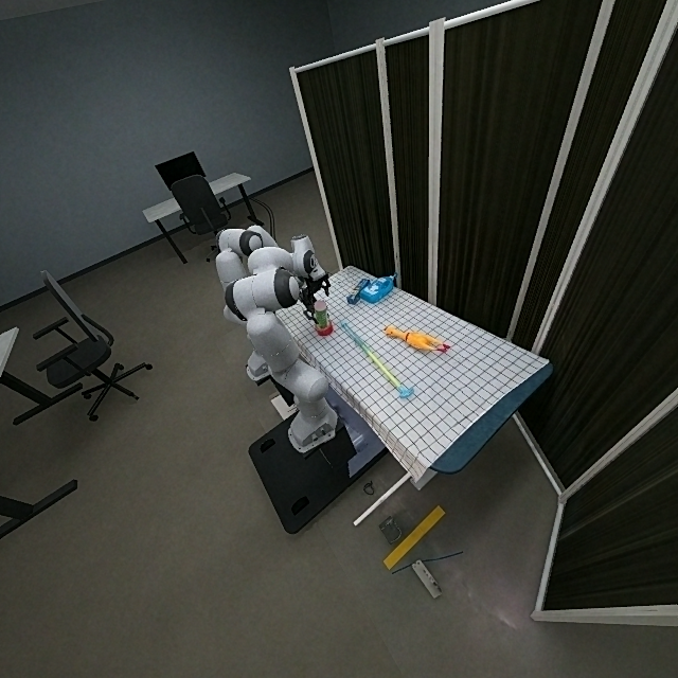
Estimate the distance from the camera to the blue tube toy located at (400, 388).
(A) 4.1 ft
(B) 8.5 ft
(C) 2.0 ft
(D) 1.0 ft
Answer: A
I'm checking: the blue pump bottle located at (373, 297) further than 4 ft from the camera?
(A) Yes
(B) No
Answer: A
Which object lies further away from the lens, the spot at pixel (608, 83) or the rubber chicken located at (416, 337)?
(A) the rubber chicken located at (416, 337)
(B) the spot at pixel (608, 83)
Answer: A
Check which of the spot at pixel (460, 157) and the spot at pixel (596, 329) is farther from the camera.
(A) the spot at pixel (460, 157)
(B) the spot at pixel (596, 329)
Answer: A
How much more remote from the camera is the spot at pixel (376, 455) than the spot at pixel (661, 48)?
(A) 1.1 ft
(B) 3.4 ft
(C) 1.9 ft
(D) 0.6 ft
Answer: B
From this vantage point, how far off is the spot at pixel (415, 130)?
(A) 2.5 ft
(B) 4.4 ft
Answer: B
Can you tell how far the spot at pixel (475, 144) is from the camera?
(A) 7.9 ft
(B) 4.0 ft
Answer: B
